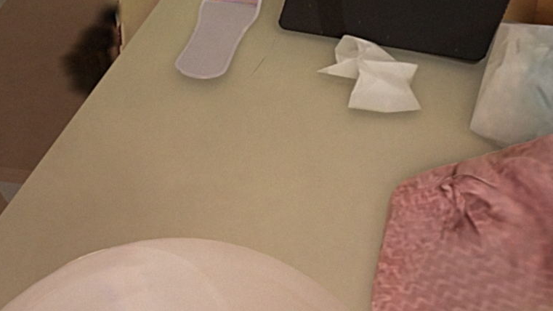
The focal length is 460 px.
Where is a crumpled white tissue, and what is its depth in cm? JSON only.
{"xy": [376, 78], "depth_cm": 49.7}
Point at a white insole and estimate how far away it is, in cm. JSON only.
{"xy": [219, 10], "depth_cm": 60.8}
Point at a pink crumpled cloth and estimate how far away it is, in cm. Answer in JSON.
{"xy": [473, 237], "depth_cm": 38.3}
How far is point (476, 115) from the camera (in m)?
0.486
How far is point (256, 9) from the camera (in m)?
0.608
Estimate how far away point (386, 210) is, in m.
0.426
